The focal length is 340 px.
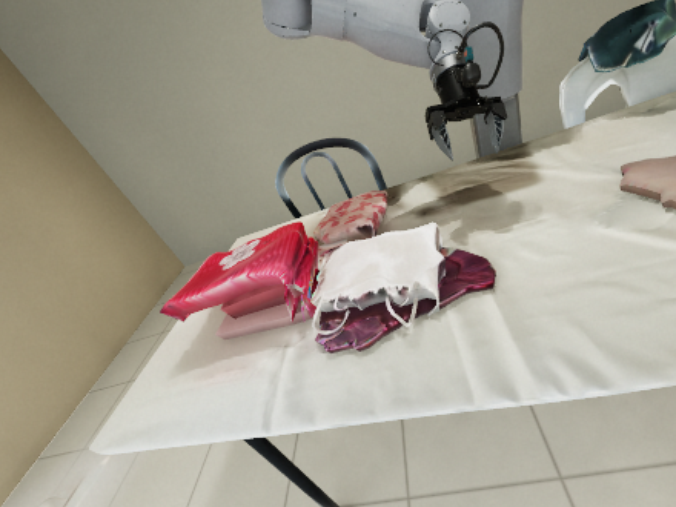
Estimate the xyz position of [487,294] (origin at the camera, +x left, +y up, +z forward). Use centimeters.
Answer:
(-24.2, -6.7, 52.2)

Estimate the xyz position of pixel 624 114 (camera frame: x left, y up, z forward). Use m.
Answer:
(-0.709, 0.339, 0.829)

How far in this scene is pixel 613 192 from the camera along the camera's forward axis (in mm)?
601

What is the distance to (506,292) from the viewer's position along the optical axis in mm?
509

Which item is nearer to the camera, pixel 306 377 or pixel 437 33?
pixel 306 377

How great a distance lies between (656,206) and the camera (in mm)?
528

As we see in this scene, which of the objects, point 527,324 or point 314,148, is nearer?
point 527,324

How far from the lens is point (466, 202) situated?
793 millimetres

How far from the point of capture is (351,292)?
0.585 metres

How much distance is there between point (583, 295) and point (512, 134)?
64.9 centimetres

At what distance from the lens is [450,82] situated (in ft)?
2.114

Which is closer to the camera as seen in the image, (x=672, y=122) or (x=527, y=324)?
(x=527, y=324)

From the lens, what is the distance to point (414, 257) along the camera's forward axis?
1.903ft

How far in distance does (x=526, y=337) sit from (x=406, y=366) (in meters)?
0.169

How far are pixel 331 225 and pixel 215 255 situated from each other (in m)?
0.282

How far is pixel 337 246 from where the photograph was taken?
800mm

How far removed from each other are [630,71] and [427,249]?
741mm
